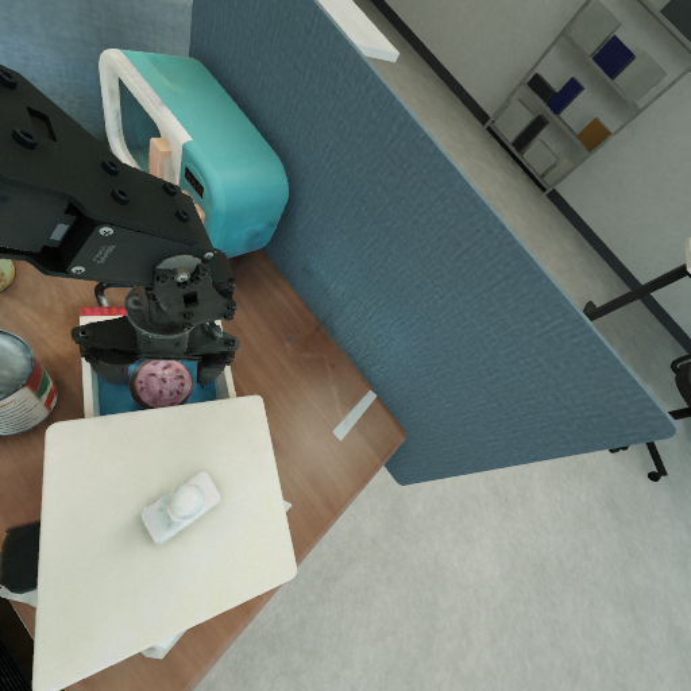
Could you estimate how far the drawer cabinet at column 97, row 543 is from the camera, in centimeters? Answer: 20.3 centimetres or so.
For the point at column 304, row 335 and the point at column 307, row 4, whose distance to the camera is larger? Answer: The point at column 304, row 335 is more distant.
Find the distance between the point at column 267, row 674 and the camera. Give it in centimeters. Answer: Close to 78.4 centimetres.
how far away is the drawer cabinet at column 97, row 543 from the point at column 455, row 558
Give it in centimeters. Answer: That's roughly 126.4 centimetres.
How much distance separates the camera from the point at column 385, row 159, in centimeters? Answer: Close to 31.8 centimetres.
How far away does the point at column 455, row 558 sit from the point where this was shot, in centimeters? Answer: It's about 114.9 centimetres away.
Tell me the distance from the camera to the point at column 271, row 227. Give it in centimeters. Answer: Maybe 43.9 centimetres.
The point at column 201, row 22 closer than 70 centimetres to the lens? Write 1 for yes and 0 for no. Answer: 1
